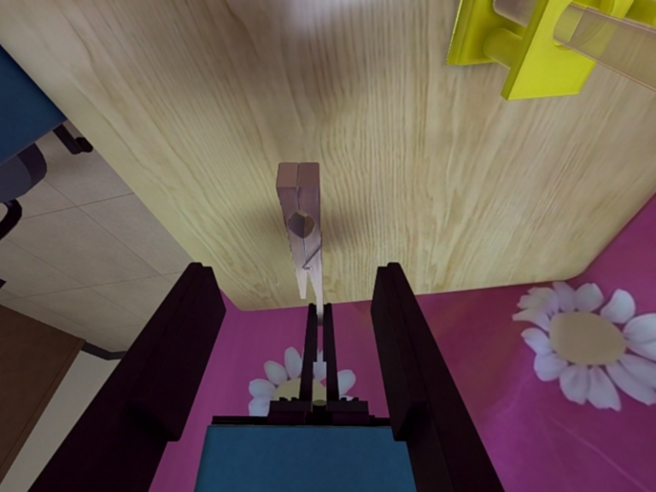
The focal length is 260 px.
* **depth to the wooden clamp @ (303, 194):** 4 inches.
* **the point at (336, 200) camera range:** 12 inches.
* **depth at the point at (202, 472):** 6 inches.
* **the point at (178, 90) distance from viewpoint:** 9 inches.
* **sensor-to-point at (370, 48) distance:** 8 inches.
